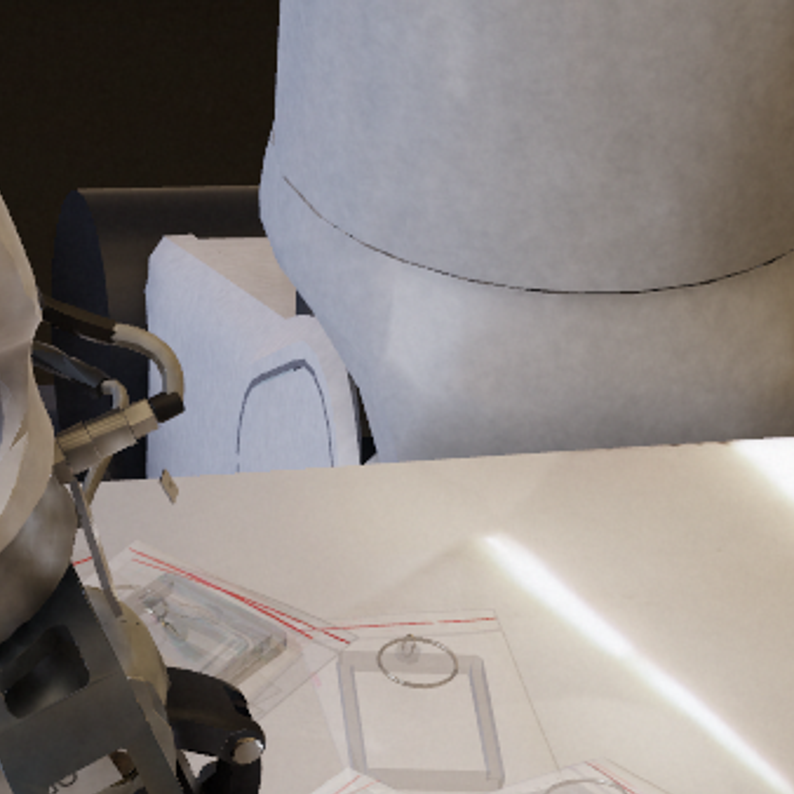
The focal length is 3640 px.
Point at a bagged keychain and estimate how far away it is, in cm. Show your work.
Position in the image: (391, 712)
Endpoints: (322, 714), (528, 697)
Apparent size = sqrt((528 - 322)**2 + (714 - 697)**2) = 207 px
Actual size ~ 6.4 cm
Depth = focal length * actual size / apparent size = 3640 * 6.4 / 207 = 112.5 cm
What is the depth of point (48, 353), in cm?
86.4
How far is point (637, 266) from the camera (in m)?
1.31
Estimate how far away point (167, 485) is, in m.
0.83
